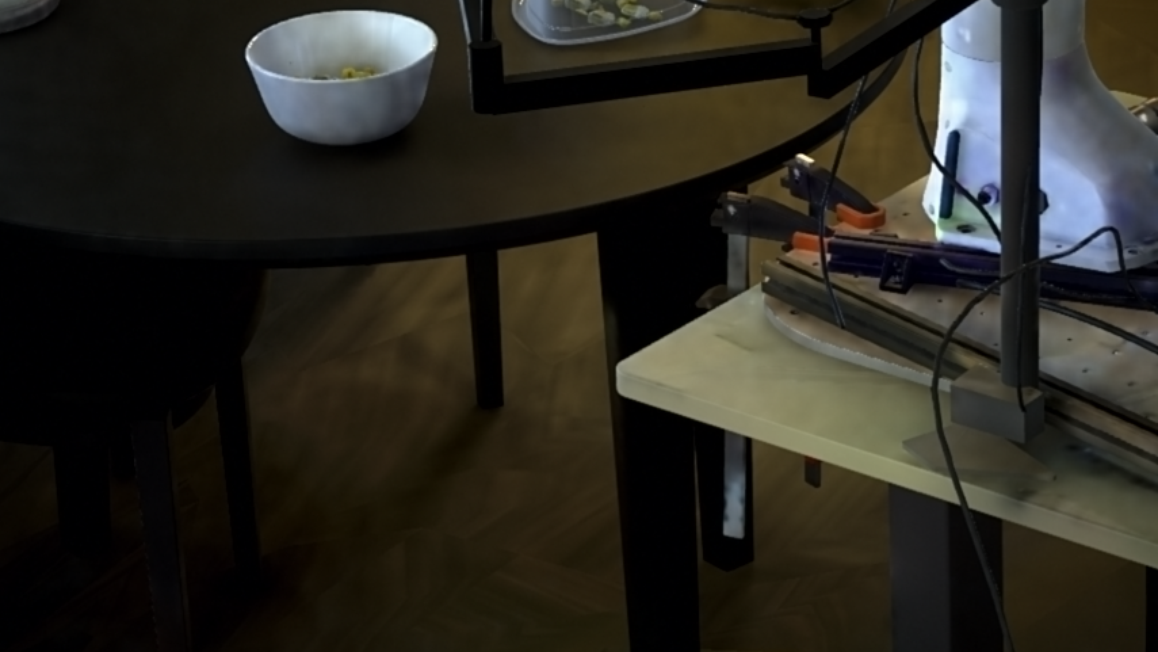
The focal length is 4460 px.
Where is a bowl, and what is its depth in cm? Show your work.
Location: (291, 52)
Endpoints: (254, 77), (429, 77)
Span in pixels = 429 - 254 = 175 px
True span ≈ 14.7 cm
Distance = focal length * true span / span in pixels = 4460 * 14.7 / 175 = 374.6 cm
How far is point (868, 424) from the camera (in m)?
3.272
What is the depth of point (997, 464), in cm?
318.7
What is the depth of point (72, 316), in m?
4.151
